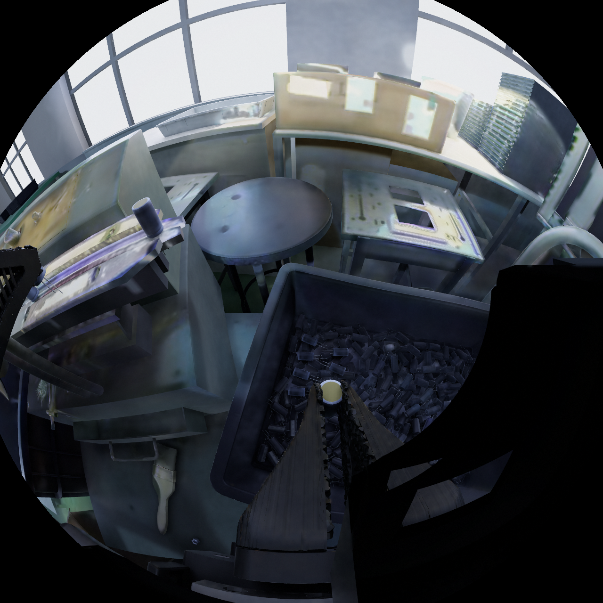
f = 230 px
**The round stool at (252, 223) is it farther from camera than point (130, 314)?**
yes

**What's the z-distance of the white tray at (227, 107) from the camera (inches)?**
19.1 in

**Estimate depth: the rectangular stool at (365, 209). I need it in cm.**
49.0 cm

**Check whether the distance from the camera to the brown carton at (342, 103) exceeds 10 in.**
yes

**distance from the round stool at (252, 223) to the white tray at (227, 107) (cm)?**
43.7 cm

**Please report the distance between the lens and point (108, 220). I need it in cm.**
13.8 cm

